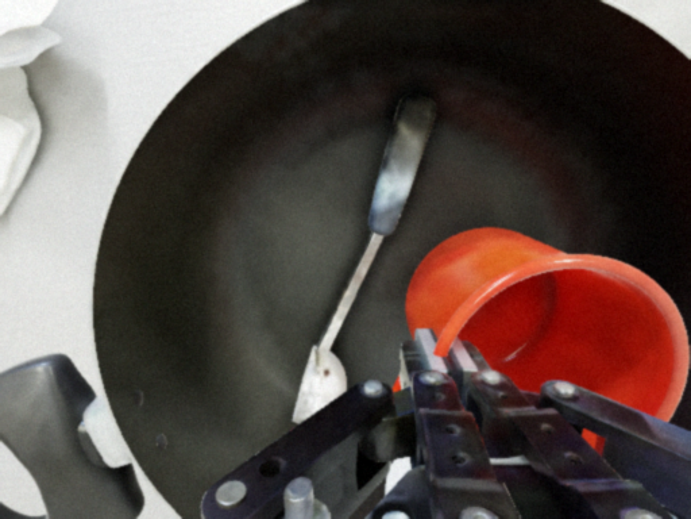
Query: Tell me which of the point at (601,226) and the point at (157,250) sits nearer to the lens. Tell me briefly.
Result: It's the point at (157,250).
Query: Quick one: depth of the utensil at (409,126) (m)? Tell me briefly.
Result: Roughly 0.211 m from the viewpoint.
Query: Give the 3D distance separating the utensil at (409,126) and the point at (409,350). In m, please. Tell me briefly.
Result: Close to 0.118 m.
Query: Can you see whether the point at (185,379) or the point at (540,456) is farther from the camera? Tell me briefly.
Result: The point at (185,379).
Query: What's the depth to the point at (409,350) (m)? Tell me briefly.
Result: Roughly 0.151 m.
